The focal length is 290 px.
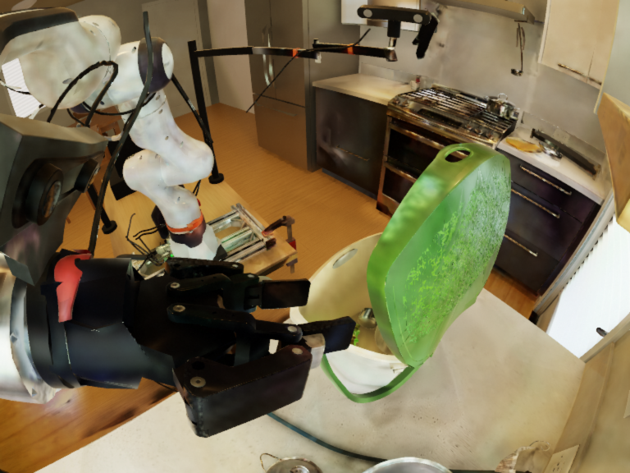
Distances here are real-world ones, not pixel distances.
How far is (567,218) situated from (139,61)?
190.3 cm

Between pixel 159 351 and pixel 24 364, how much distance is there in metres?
0.07

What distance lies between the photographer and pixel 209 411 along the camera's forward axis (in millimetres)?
89

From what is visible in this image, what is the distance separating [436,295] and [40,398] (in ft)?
0.94

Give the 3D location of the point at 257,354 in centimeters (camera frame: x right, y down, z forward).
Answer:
(-3.0, 6.2, 14.3)

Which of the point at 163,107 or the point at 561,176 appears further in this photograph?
the point at 561,176

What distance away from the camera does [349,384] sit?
438 millimetres

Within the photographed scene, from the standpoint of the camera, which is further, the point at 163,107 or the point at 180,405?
the point at 163,107

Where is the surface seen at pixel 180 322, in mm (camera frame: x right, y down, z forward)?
(-65, 41, 126)

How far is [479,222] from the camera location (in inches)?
10.03

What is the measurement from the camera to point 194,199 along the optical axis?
770mm

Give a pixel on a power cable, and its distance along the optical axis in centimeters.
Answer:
[299,431], 41.9 centimeters

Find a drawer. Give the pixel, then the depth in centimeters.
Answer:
[526, 254], 152.3 centimeters

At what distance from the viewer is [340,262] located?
0.46 metres

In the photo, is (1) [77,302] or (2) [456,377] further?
(2) [456,377]

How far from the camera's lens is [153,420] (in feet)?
1.38

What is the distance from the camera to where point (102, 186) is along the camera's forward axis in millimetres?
187

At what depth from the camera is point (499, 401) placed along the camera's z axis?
433mm

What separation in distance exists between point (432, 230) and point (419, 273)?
3.3 centimetres
